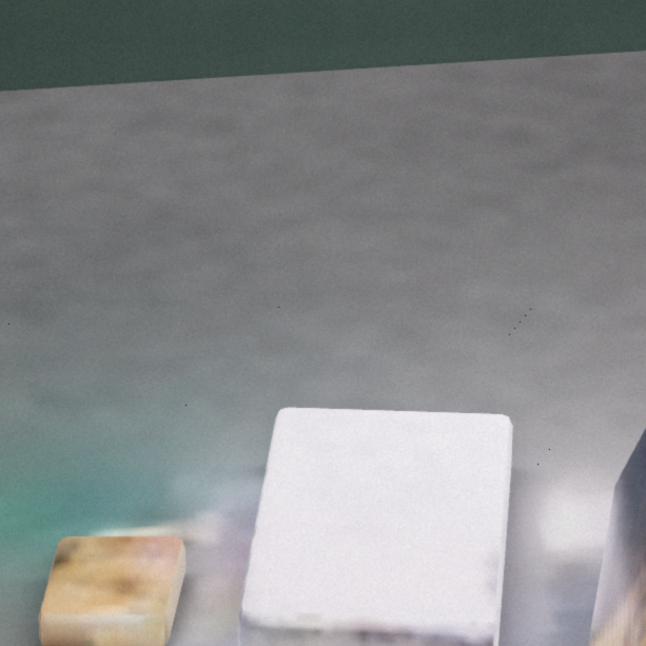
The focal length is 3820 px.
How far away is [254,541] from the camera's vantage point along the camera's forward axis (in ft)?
2.073

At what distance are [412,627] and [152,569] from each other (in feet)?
0.153

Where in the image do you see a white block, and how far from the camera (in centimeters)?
(386, 541), 63.1 centimeters

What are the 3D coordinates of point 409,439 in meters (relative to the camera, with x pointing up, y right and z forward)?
(-0.020, 0.015, 0.656)

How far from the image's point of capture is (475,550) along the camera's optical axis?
2.061ft

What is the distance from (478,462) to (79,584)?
7.3cm

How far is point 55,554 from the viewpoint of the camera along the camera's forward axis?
63.7cm

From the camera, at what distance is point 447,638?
0.614 m

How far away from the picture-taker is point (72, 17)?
0.825m

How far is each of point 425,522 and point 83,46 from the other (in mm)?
211

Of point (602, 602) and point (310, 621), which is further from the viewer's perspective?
point (310, 621)

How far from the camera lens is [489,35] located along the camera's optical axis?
0.814 m

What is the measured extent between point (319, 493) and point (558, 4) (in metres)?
0.214

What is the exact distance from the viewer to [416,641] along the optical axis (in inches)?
24.22

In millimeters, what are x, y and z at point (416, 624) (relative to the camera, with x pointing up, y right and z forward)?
(-48, 15, 614)

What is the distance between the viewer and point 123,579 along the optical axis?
2.062 feet

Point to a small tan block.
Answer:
(149, 573)
